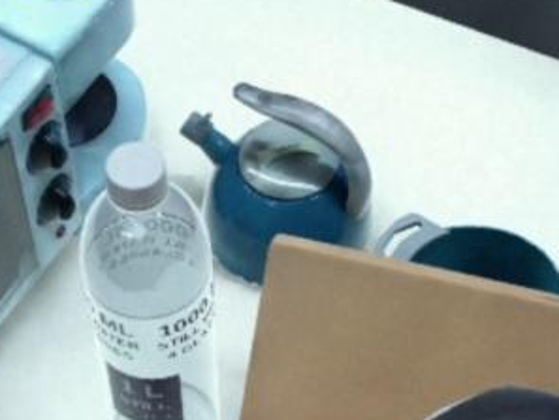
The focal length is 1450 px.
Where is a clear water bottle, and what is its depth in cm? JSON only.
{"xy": [123, 257], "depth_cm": 76.0}
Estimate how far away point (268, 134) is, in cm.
101.6
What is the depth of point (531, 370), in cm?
87.7
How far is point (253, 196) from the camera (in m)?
1.000
